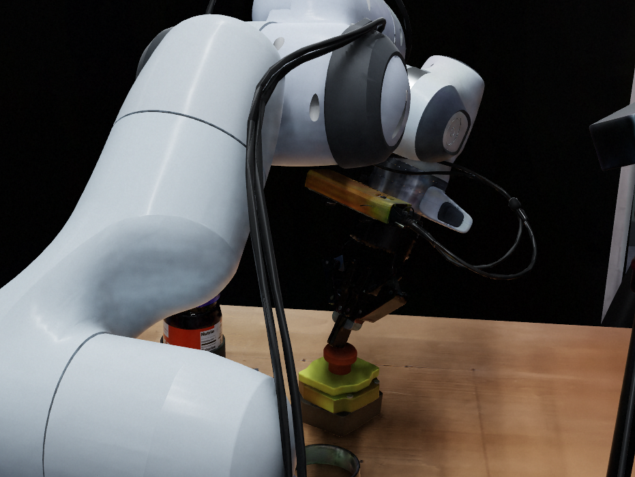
- depth to the stop button @ (337, 393): 1.36 m
- point (534, 464)-point (626, 338) closer to camera: Point (534, 464)
- range point (590, 430) to the stop button @ (337, 393): 0.31 m
- nearer the camera, point (102, 142) or point (590, 430): Point (590, 430)
- distance from camera to point (215, 396): 0.65 m
- measured depth of point (466, 183): 1.86 m
